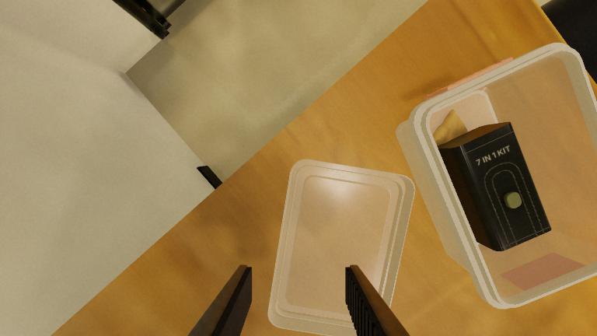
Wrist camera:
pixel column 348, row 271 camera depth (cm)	10.6
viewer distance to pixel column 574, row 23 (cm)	27.1
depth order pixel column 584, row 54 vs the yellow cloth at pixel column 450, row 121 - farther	pixel column 584, row 54
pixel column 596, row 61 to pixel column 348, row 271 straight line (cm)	45.7
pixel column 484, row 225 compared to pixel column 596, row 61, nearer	pixel column 484, row 225
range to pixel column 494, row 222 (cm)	14.7
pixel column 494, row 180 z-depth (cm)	14.4
